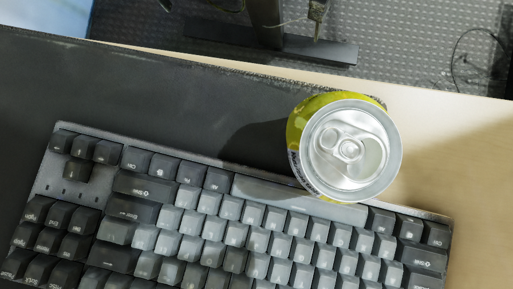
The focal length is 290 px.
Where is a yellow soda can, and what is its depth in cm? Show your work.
Location: (345, 160)
Opposite edges: (288, 154), (401, 140)
Size in pixels = √((401 - 288)² + (154 - 140)²) = 114 px
Actual size ≈ 6.1 cm
Depth = focal length × actual size / size in pixels = 290 × 6.1 / 114 = 15.5 cm
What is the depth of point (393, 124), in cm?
14.9
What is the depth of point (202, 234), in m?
0.232
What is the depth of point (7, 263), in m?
0.223
